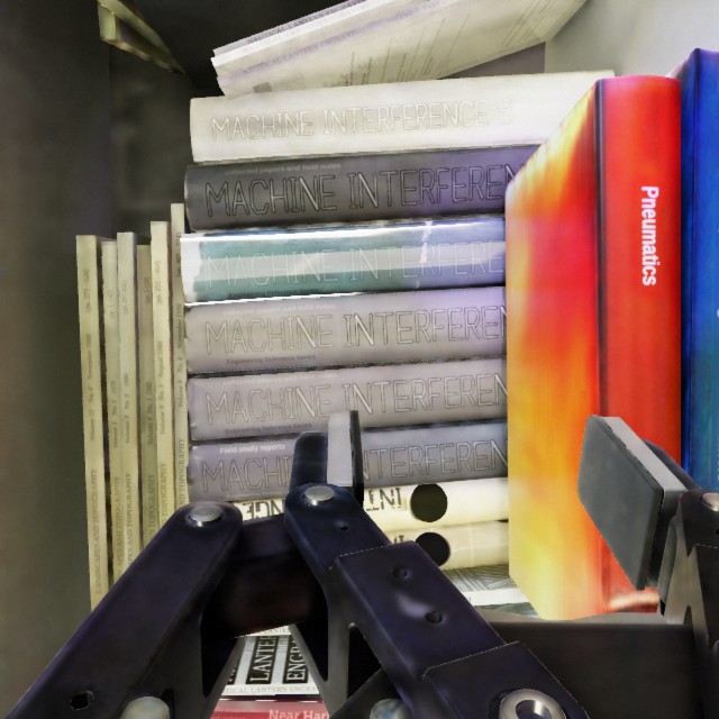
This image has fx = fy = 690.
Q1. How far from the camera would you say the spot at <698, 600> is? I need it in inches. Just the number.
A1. 3.6

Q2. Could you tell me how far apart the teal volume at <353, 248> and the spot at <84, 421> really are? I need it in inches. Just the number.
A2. 7.8

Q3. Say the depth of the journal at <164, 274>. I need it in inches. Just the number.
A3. 16.3

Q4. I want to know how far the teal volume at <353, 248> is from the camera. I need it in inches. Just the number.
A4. 16.2

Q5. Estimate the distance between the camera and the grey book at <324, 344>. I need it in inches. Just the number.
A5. 16.4

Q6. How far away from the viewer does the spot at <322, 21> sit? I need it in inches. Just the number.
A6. 14.1

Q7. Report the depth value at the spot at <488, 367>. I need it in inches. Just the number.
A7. 16.7

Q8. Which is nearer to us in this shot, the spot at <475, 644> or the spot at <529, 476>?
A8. spot at <475, 644>

